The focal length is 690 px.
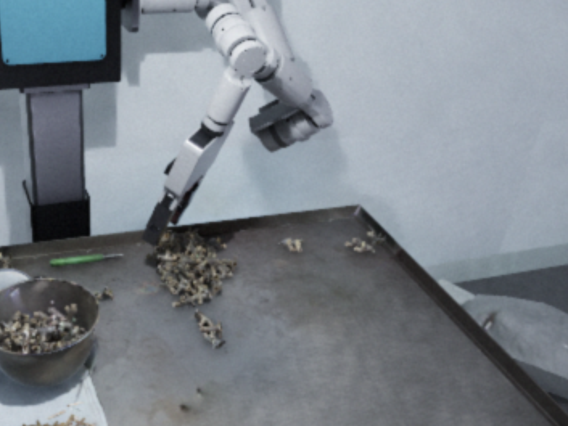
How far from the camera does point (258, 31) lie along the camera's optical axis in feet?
4.823

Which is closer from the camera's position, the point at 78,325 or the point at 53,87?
the point at 78,325

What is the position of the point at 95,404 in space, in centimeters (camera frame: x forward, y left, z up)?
(111.7, 31.1, -31.7)

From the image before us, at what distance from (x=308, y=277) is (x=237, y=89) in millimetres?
502

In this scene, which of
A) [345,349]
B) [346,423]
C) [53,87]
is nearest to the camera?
[346,423]

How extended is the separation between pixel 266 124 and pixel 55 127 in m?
0.468

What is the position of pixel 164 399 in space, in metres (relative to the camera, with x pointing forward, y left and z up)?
(1.163, 0.204, -0.318)

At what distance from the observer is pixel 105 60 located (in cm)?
144.8

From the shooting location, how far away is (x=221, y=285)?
146.4 centimetres

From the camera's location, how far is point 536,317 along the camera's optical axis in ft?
7.486

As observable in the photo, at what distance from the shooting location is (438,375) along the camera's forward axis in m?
1.311

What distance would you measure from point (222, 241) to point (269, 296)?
223mm

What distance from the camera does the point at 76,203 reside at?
1597mm

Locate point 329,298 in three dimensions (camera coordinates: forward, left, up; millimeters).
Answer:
(1474, -93, -180)

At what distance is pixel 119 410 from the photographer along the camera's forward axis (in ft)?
3.699

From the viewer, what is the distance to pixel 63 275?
4.664 ft

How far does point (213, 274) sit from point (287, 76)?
43.6 cm

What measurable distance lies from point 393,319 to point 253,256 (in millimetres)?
342

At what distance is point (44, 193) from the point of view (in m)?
1.555

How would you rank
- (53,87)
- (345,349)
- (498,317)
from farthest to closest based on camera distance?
(498,317) > (53,87) > (345,349)

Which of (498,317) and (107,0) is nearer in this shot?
(107,0)

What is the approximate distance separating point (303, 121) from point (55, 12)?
55.1cm

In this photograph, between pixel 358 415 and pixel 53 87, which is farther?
pixel 53 87
